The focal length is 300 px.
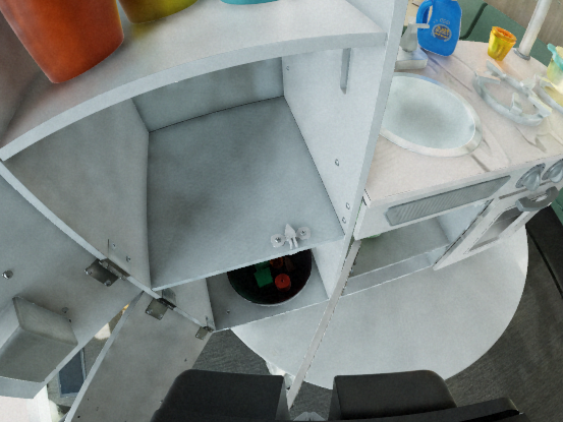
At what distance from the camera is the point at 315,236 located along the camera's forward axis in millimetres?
345

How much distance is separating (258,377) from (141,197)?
0.38 meters

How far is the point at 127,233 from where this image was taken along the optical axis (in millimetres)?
306

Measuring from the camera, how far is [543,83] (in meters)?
0.35

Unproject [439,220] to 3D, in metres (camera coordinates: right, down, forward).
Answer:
(0.310, 0.014, 0.538)

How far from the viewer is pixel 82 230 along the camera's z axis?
0.706 feet

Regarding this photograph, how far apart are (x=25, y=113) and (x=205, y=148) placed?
30.3 centimetres

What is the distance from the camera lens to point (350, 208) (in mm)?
297

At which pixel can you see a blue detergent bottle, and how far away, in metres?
(443, 42), 0.385 metres

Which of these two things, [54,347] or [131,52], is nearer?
[131,52]

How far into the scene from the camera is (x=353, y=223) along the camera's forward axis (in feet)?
1.06

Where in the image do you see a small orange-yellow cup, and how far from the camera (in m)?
[501, 39], 0.374 m

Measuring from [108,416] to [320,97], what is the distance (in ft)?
1.65

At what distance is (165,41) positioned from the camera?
15.2 cm

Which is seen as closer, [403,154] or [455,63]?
[403,154]

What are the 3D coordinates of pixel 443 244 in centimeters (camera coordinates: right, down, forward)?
(30.7, 6.0, 51.3)

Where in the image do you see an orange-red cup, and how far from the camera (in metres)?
[66, 17], 0.112 metres

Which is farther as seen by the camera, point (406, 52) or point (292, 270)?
point (292, 270)

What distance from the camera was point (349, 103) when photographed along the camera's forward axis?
0.23 m

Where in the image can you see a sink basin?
[444,130]

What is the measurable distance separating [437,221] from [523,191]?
0.648 feet
